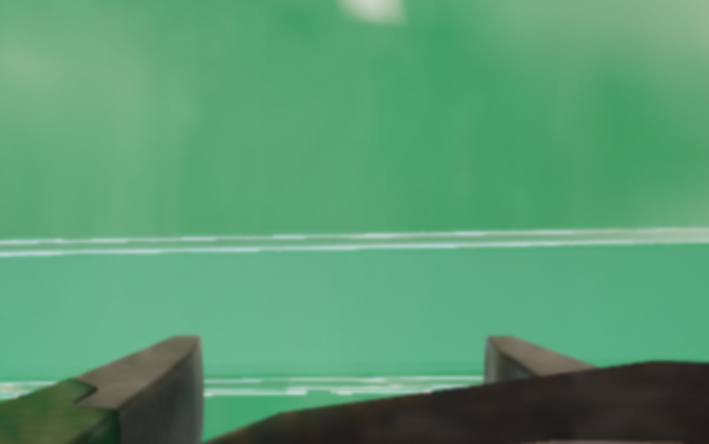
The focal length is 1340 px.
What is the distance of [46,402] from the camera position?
0.470 feet

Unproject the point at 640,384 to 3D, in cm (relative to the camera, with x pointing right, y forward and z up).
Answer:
(1.0, 4.6, -0.6)

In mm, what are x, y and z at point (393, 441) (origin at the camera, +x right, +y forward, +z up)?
(1, 50, -8)

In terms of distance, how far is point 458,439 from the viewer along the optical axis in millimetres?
49

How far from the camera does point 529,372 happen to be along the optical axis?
16.3 centimetres

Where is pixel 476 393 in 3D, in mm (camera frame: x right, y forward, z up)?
(5, 50, -6)

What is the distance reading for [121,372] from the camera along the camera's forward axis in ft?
0.533

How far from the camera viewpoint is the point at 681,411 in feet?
0.146

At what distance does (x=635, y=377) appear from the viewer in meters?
0.046

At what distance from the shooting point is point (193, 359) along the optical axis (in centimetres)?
17.9

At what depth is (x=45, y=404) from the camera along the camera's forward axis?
14.2 centimetres

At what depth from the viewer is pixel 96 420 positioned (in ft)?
0.441
